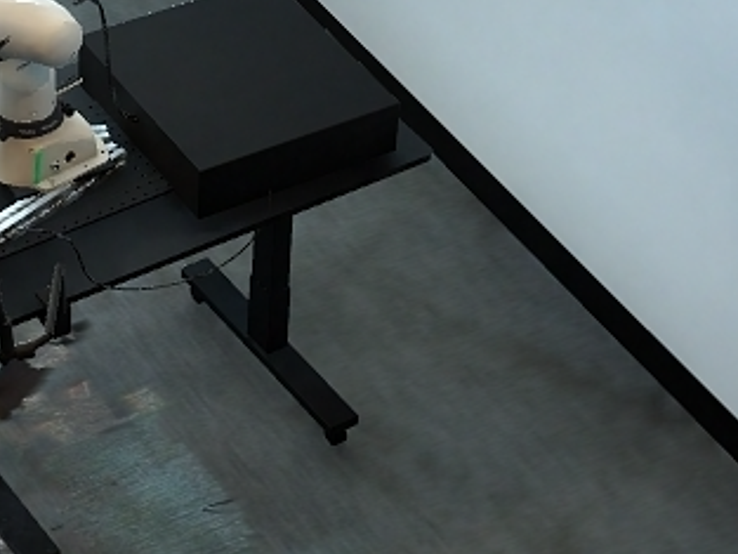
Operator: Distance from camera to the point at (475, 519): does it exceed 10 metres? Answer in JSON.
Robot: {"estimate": false}
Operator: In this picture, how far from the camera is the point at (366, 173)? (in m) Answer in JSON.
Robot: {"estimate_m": 4.88}
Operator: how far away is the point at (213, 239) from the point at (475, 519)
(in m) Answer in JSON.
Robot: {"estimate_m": 0.92}
